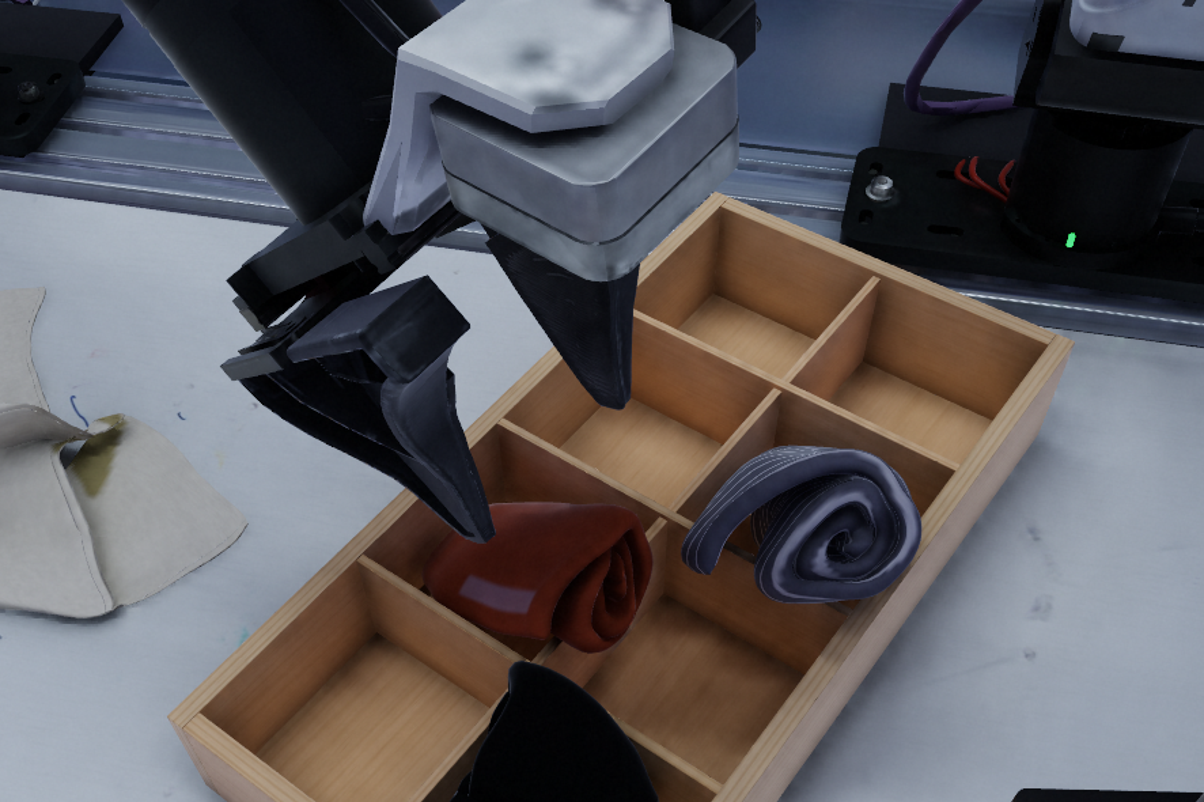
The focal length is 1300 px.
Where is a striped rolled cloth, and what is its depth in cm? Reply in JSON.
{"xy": [805, 496], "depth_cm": 40.1}
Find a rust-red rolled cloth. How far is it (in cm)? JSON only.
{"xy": [593, 597], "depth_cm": 38.7}
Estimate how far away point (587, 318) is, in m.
0.366
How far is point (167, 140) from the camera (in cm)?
68.0
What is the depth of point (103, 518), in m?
0.513
